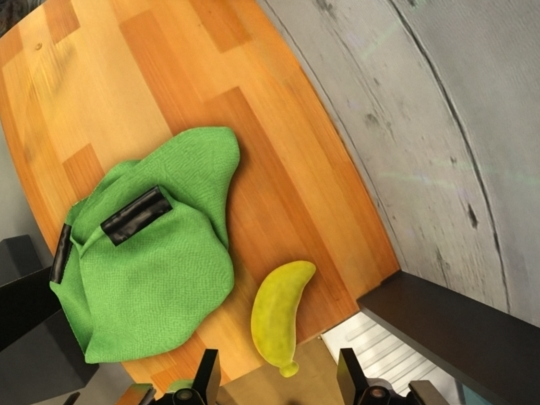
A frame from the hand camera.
Q: The green towel at x=131, y=298 sideways from the fingers: how far?
A: left by 10.3 cm
Q: What's the spacing between the jaw tips and the yellow toy food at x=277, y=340?
A: 3.3 cm
Q: Alignment to the spot at x=387, y=188, two components please: lateral and vertical.
A: right by 7.5 cm / up by 9.3 cm
Q: Is the gap between the fingertips and the spot at x=161, y=36 smaller than 10 cm? Return a boolean.
A: false
